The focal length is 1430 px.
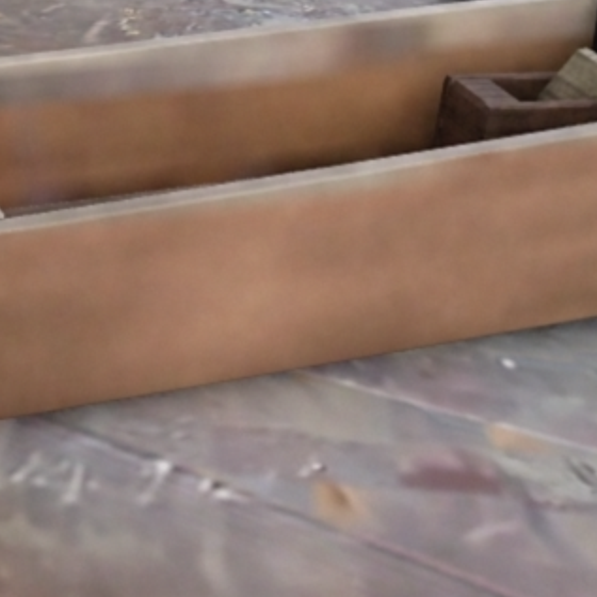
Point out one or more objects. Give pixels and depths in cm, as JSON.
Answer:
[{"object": "open wooden box", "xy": [104, 181], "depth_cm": 56.8}]

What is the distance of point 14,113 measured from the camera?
0.536 metres

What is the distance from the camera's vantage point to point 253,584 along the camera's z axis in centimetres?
37.7

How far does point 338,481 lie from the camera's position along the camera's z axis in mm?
426

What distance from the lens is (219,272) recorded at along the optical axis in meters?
0.449

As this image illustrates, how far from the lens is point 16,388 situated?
42.8 cm

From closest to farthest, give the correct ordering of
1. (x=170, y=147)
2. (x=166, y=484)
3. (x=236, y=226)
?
(x=166, y=484)
(x=236, y=226)
(x=170, y=147)

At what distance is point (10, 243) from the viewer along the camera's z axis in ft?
1.340

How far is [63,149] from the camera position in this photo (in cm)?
55.3

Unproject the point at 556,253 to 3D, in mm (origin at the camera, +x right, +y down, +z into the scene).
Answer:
(89, -16, 517)

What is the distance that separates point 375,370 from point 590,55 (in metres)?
0.214

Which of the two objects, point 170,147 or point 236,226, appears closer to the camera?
point 236,226

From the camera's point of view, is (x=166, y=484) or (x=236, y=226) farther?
(x=236, y=226)

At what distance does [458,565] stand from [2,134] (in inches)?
9.81

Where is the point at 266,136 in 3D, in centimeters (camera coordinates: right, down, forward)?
(-1.4, -6.7, 59.9)

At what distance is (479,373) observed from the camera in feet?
1.622

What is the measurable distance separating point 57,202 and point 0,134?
38mm

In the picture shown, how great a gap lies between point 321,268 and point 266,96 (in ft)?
0.471
